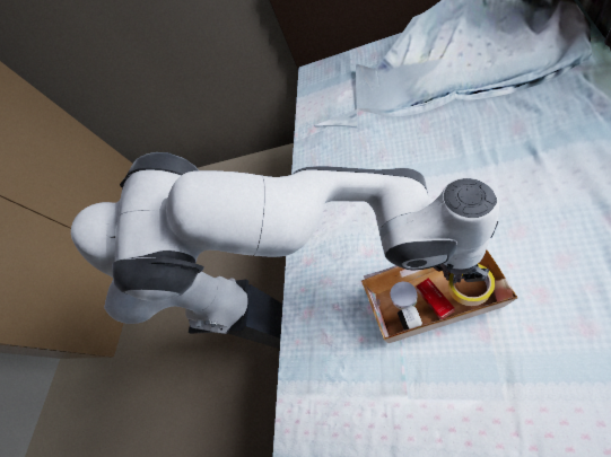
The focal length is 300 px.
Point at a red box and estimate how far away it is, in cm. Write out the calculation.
Position in the image: (439, 310)
Opposite edges: (421, 282), (448, 314)
Apparent size = √((448 - 421)² + (314 - 282)²) = 42 px
Physical size ≈ 10.1 cm
Depth = focal length · physical size / apparent size = 300 · 10.1 / 42 = 72.1 cm
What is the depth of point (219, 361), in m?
1.511
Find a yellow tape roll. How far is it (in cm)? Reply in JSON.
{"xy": [462, 300], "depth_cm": 68.0}
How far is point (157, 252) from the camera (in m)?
0.374
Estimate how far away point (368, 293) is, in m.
0.754
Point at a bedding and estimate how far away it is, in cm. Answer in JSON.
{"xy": [530, 37], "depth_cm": 93.4}
